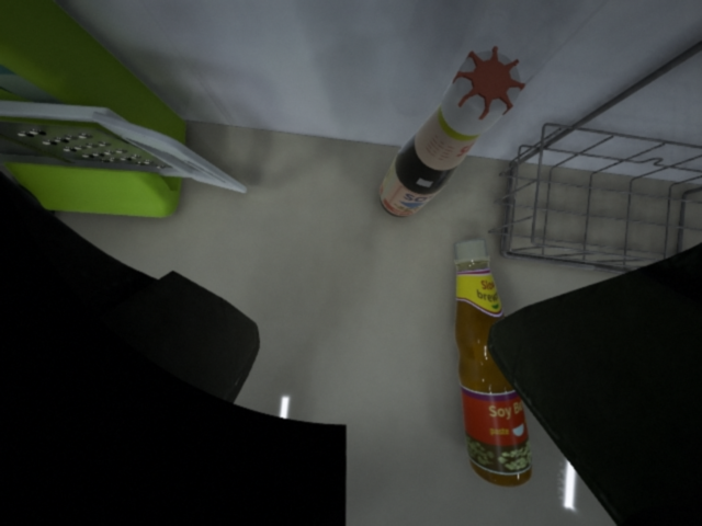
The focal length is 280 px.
depth at the amber-brown sauce bottle at pixel (500, 408)	25.3 centimetres.
the grey wire rack at pixel (692, 49) camera distance	15.2 centimetres.
pixel (429, 143) camera depth	16.7 centimetres.
the dark sauce bottle at pixel (417, 167) depth value	19.2 centimetres.
pixel (196, 320) distance from lens	6.6 centimetres.
straight-line distance the grey wire rack at pixel (692, 49) to the amber-brown sauce bottle at pixel (500, 408)	27.1 centimetres.
measured distance pixel (691, 393) to pixel (579, 323)	2.1 centimetres.
viewer distance to pixel (473, 58)	12.4 centimetres.
